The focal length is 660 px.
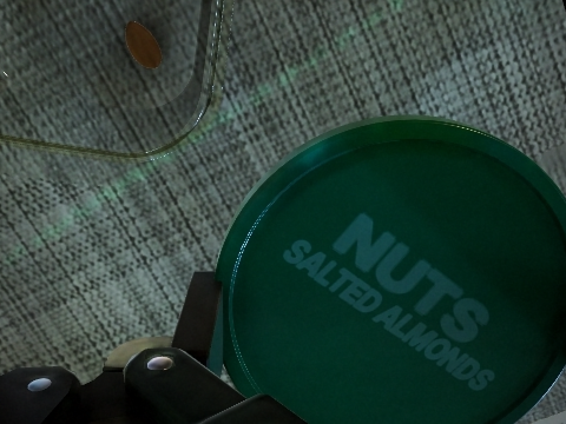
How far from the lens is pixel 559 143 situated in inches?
9.16

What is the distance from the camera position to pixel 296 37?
0.218 metres

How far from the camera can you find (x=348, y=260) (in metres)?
0.149

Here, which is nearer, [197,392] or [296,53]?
[197,392]

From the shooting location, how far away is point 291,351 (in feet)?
0.509

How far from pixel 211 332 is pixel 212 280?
22mm

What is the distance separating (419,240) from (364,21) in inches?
3.84

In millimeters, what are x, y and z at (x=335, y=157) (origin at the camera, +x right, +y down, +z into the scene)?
(11, -12, 141)

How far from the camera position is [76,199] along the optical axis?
0.777 feet

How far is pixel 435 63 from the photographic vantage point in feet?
0.728

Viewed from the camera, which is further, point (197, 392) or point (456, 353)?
point (456, 353)

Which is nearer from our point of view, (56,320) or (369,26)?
(369,26)

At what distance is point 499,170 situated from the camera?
14.3 cm

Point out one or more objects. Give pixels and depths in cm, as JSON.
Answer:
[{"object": "almond", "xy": [138, 44], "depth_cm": 21.0}]

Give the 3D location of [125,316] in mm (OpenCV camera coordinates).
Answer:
(-60, 40, 254)

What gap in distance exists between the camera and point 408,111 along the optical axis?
22.8cm

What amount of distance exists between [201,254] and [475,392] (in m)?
0.118

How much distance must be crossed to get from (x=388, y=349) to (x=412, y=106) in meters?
0.101
